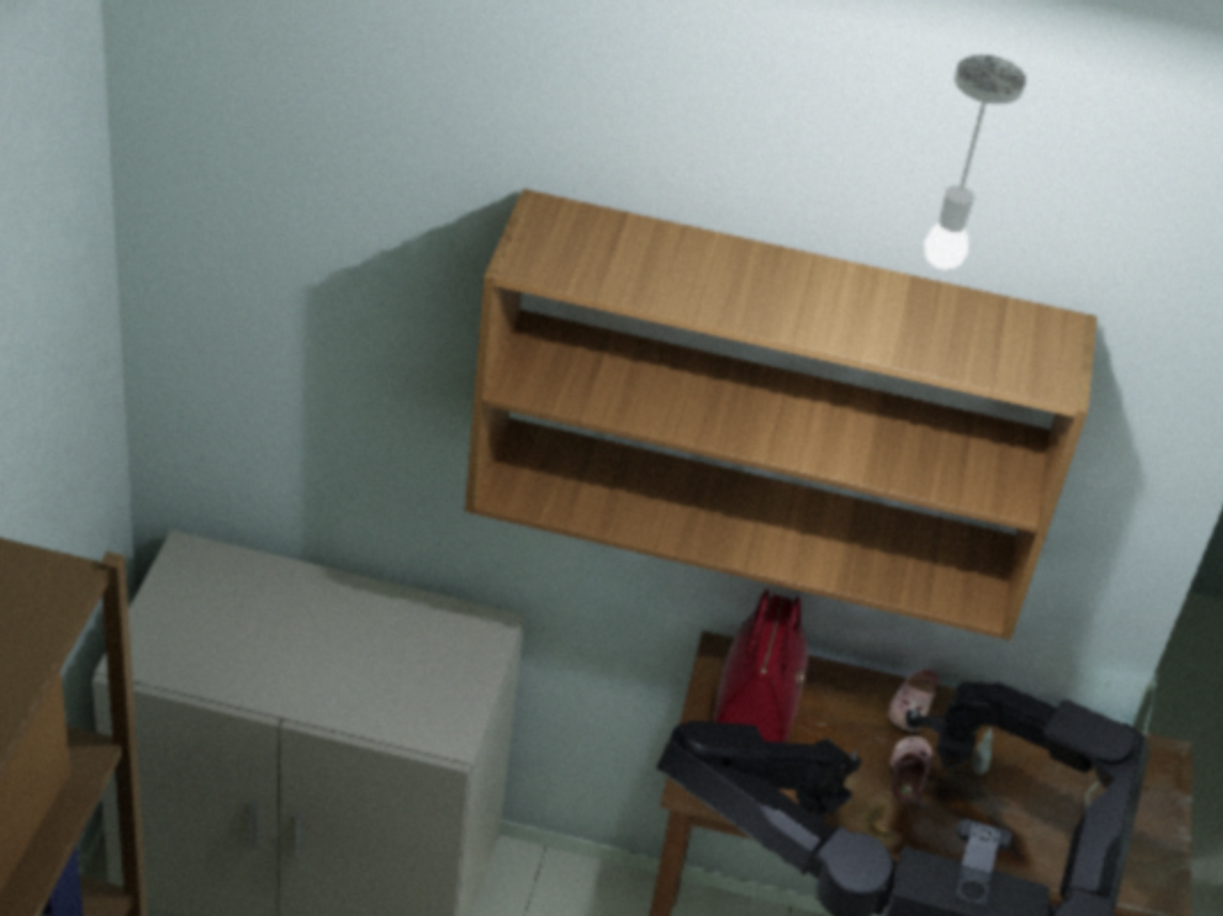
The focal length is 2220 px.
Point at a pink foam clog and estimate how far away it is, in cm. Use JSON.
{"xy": [907, 765], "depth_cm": 445.1}
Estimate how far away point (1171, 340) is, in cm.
397.3
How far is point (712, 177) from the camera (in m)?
3.956
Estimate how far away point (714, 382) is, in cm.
415.5
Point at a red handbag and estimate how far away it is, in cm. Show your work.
Location: (776, 627)
Opposite edges: (727, 654), (804, 674)
Apparent span = √((804 - 727)² + (674 - 654)²) = 80 px
True span ≈ 15.9 cm
Depth = focal length × true span / apparent span = 2220 × 15.9 / 80 = 441.2 cm
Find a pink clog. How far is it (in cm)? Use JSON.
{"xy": [921, 699], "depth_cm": 452.8}
